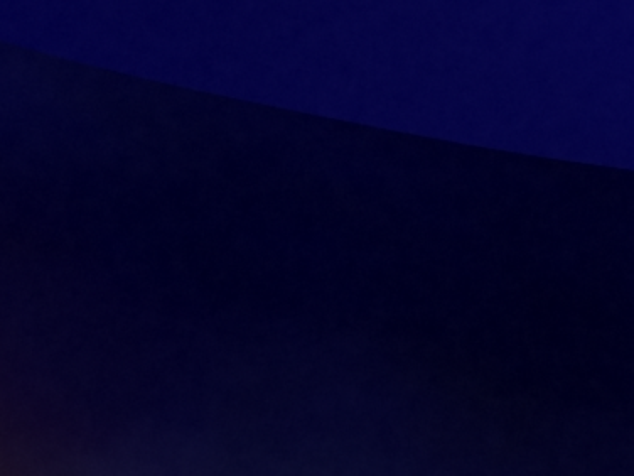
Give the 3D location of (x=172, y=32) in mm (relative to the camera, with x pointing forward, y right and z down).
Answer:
(37, -4, -6)

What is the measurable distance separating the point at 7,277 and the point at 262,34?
0.011 meters

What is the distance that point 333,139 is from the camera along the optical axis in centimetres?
3.5

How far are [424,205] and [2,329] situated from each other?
16mm

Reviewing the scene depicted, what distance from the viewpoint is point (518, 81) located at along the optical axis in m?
0.035

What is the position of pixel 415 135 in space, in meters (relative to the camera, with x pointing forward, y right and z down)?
(0.034, 0.003, -0.003)

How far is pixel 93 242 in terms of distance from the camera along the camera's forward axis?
0.038m

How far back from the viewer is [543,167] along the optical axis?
0.034 m

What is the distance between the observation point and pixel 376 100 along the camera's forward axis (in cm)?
3.5

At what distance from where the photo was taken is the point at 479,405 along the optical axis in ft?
0.120

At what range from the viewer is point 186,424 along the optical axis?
0.140 ft

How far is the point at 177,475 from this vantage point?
0.150ft

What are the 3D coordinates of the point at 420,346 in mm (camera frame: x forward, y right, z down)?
(36, 3, 3)

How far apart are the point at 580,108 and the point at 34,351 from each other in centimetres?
2.0

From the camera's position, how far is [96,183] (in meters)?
0.038
